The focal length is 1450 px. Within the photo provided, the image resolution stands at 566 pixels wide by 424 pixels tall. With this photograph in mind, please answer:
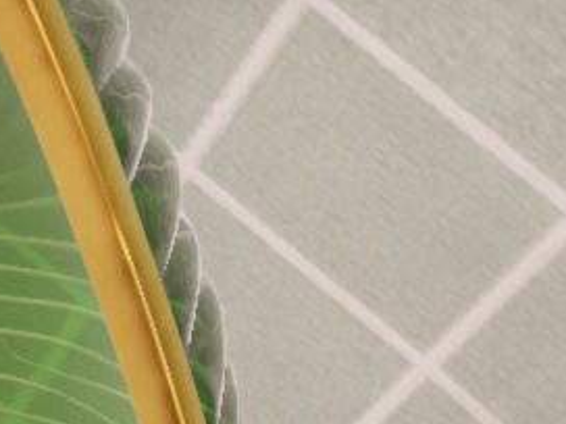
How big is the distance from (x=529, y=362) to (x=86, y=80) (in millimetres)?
151

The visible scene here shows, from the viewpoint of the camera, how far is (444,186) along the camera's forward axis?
0.204 metres

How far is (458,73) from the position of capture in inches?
7.61

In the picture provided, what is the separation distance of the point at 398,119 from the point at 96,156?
0.432 feet

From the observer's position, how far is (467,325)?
21.5 cm

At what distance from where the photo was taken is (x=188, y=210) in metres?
0.228

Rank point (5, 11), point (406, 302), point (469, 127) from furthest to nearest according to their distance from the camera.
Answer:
point (406, 302) > point (469, 127) > point (5, 11)

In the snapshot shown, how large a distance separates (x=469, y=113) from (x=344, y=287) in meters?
0.039

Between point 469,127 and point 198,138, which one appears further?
point 198,138

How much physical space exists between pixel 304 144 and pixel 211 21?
22 mm

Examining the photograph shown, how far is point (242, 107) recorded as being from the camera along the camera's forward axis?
212 mm

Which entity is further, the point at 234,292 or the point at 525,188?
the point at 234,292

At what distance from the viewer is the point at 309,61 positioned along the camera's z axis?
0.203m

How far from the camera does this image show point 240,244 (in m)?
0.226

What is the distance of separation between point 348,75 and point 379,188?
18mm

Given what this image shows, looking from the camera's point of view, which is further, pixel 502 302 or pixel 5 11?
pixel 502 302

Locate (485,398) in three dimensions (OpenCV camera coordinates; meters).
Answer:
(0.030, 0.028, 0.220)

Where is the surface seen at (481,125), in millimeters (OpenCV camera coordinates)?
(26, -12, 196)

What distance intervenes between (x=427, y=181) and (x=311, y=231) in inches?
0.89

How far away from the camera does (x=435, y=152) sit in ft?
0.661

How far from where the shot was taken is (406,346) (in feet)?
0.728

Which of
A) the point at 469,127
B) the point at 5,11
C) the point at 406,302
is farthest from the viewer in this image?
the point at 406,302

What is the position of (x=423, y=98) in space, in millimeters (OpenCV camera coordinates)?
(19, -15, 198)
